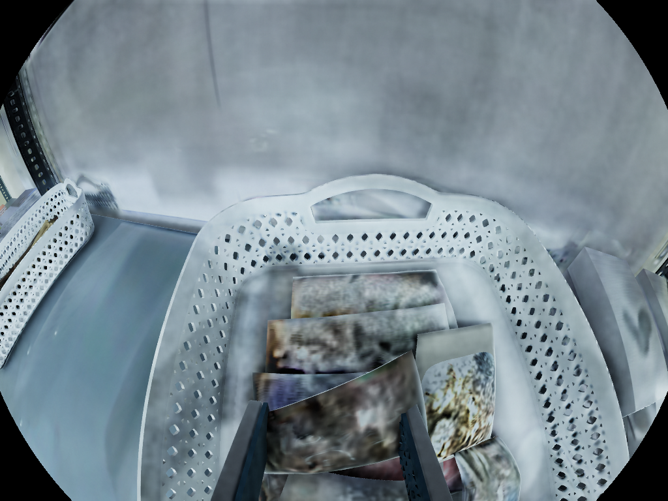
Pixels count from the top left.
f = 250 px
Prompt: Please tell me whether the white basket seen at (233,374) or the spot at (334,498) is farther from the camera.
Response: the white basket seen at (233,374)

Prompt: I'd like to know the distance between the spot at (462,258) and the white basket seen at (233,374). Round it.
Response: 22 cm

Prompt: Does the spot at (229,402) lie beyond 7 cm of the camera? True or false?
Response: true

